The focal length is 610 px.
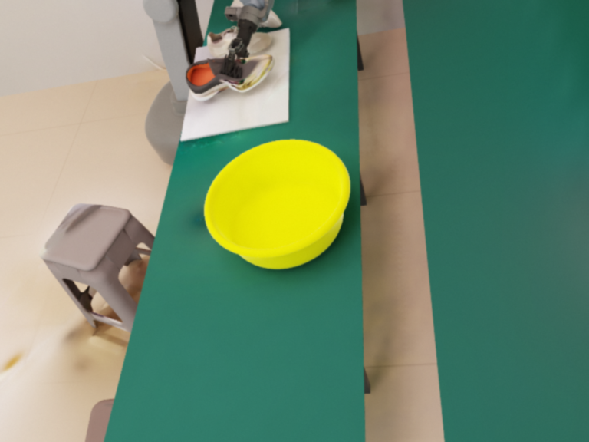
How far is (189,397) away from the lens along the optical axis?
1.452 metres

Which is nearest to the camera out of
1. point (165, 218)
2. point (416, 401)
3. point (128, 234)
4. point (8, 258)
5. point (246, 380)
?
point (246, 380)

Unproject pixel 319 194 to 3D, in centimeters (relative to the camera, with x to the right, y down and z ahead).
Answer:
(7.2, -7.6, 174.6)

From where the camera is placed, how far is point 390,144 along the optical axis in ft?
9.273

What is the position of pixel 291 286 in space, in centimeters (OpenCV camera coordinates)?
(-0.7, 17.0, 157.7)

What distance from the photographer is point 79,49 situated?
3.588m

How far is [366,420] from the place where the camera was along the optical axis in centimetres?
206.2

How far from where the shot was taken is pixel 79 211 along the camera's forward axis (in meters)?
2.304

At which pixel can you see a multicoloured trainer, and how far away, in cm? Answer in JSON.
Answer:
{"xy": [201, 76], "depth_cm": 207.9}

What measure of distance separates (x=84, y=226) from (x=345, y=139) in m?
1.040

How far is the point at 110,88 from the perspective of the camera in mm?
3669

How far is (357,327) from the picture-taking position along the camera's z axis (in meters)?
1.460

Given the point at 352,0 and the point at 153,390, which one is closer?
the point at 153,390

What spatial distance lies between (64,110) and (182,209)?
2.169 metres

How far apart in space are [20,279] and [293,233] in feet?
5.793

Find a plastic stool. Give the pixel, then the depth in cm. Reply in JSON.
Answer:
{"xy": [106, 236], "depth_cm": 217.9}

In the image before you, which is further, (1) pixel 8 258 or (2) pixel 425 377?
(1) pixel 8 258

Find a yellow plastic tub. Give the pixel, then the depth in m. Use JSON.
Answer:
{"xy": [272, 192], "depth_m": 1.796}

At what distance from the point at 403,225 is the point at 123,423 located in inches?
57.12

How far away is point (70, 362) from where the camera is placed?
2502 mm
